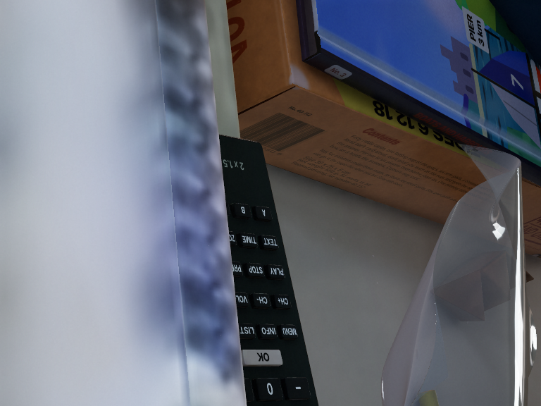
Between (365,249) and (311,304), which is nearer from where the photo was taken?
(311,304)

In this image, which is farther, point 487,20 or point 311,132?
point 487,20

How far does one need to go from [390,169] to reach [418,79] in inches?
1.93

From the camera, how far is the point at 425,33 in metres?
0.576

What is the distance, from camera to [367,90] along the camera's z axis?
535 mm

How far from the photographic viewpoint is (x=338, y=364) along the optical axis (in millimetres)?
563

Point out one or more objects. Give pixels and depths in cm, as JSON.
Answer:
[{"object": "clear plastic bag", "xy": [471, 347], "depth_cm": 49.8}]

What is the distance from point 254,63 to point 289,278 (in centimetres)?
14.3

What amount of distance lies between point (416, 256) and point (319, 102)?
14.3 cm

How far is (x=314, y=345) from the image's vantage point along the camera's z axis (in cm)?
55.4

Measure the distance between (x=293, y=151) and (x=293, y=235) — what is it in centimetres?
3.5

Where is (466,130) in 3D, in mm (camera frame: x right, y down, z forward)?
(82, -30, 577)

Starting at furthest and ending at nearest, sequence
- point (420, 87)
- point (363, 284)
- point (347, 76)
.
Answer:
point (363, 284)
point (420, 87)
point (347, 76)

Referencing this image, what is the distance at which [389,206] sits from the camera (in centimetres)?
63.4

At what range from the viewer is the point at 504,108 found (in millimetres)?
612

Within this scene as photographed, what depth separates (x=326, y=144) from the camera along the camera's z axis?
557 mm

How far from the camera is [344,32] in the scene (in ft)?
1.718

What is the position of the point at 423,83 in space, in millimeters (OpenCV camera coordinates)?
(62, -48, 560)
